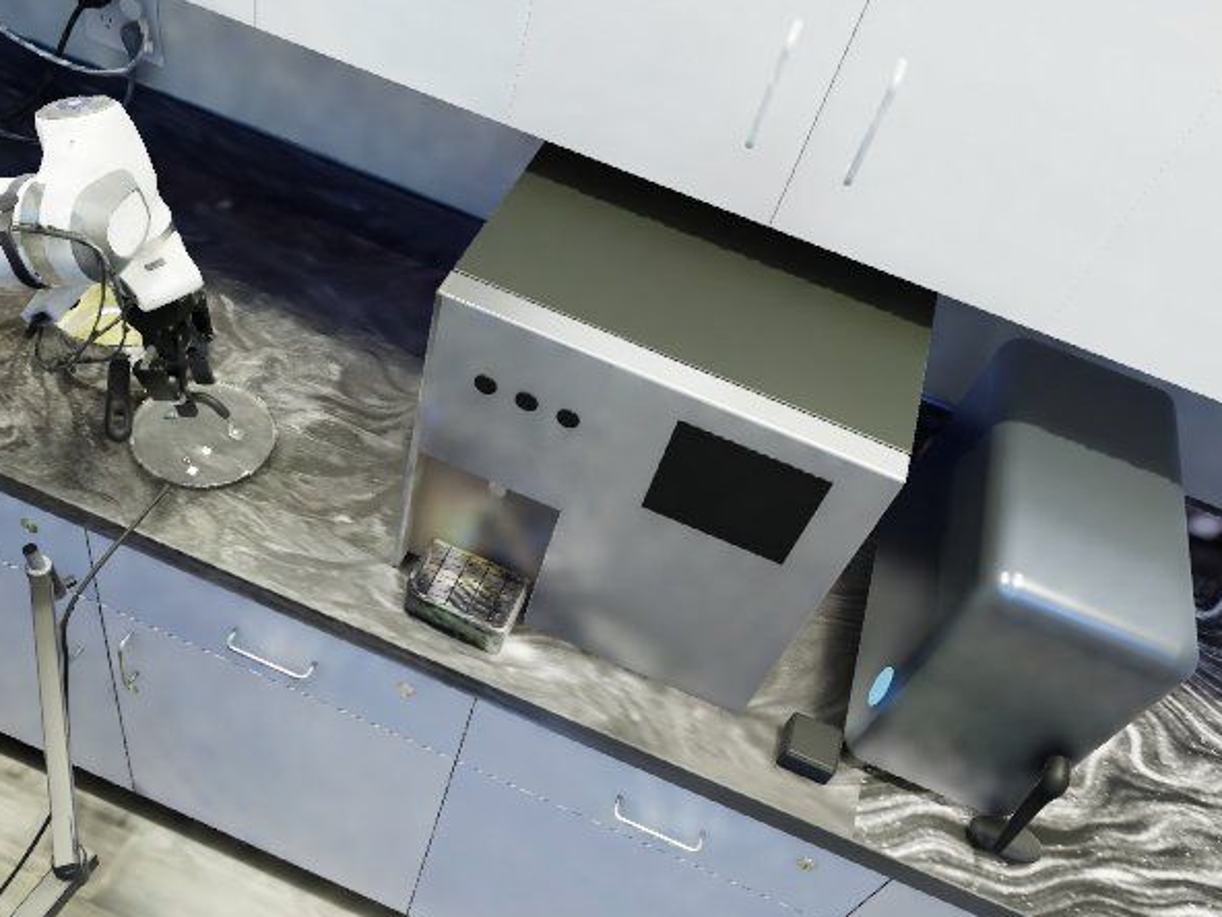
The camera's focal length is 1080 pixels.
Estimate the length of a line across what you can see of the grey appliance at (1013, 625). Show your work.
Actual size ≈ 48.3 cm
Edges: (906, 778), (1172, 400)
Apparent size = √((1172 − 906)² + (778 − 400)²) = 462 px
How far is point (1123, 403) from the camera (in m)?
1.129
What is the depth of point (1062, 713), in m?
1.003
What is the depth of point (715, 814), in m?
1.192
